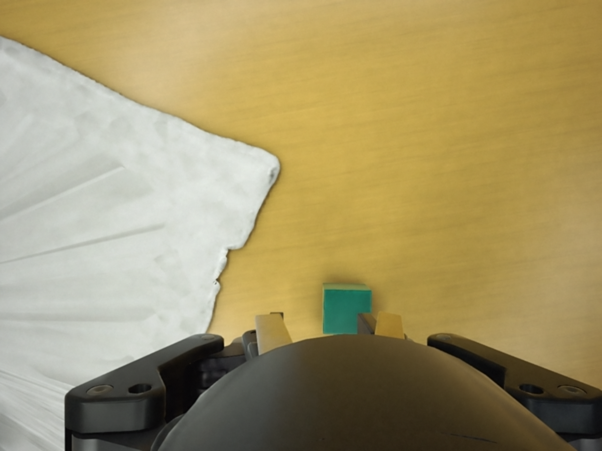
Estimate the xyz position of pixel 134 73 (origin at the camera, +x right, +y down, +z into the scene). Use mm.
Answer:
(-114, -105, 262)

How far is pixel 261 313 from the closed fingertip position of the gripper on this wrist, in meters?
0.076

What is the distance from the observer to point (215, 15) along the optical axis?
26.0 centimetres

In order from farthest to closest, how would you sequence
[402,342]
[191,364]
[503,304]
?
[503,304] → [191,364] → [402,342]

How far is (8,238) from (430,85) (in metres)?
0.306

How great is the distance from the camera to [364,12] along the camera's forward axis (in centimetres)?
25.8

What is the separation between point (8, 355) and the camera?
0.261 m

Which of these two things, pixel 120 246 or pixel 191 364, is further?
pixel 120 246

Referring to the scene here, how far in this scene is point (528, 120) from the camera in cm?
25.5

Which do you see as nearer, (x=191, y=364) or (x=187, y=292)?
(x=191, y=364)

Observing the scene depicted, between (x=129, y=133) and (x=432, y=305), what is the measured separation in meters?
0.237

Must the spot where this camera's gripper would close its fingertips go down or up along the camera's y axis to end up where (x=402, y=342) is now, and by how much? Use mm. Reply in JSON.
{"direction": "up", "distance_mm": 36}

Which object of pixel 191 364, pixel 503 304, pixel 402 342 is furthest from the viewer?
pixel 503 304

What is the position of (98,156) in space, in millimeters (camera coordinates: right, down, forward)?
(-138, -47, 259)

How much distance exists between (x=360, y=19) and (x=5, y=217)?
27.8 centimetres

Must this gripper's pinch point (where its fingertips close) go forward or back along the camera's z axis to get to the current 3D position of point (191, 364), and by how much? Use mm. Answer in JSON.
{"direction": "back", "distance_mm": 55}

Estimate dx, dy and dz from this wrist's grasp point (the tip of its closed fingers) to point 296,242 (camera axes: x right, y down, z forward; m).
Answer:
(-0.012, -0.043, 0.066)

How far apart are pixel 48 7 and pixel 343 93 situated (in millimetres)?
212

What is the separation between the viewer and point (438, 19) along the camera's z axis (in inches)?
10.11

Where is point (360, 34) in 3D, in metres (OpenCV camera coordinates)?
(0.041, -0.130, 0.258)

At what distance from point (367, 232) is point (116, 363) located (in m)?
0.192

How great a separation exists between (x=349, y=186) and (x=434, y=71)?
0.316ft

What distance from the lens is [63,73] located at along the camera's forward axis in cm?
25.8

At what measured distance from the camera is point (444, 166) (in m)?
0.257

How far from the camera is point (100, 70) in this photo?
26.2 centimetres

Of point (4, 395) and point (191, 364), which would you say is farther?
point (4, 395)

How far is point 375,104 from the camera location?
0.258 metres
